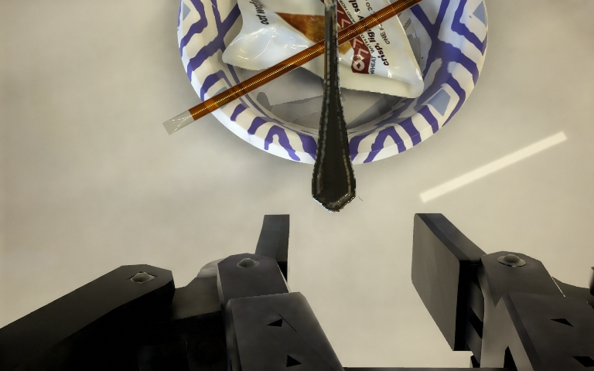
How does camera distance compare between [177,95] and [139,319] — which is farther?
[177,95]

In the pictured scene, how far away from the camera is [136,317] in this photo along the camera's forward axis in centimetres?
7.8

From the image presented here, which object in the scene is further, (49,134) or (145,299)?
(49,134)

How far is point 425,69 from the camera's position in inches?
9.92

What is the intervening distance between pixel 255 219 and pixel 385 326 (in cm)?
8.2

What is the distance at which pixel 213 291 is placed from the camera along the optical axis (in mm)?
92

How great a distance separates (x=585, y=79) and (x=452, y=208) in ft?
0.35

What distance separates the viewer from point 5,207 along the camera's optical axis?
0.25m

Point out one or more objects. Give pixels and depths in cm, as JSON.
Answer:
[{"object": "silver spoon", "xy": [333, 178], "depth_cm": 20.1}, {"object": "sealed plastic honey straw", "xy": [283, 66], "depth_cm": 21.9}]

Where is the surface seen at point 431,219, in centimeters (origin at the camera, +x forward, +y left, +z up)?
(12.7, -3.6, -0.9)

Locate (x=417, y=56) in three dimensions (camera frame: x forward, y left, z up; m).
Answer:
(0.260, -0.066, 0.071)

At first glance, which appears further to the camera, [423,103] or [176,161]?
[176,161]

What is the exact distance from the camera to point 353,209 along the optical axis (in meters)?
0.24

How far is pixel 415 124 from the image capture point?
0.712 feet

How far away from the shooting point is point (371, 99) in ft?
0.83

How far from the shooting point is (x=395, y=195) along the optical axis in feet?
0.81

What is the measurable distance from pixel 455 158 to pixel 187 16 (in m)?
0.15

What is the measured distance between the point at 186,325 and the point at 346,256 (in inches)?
6.37
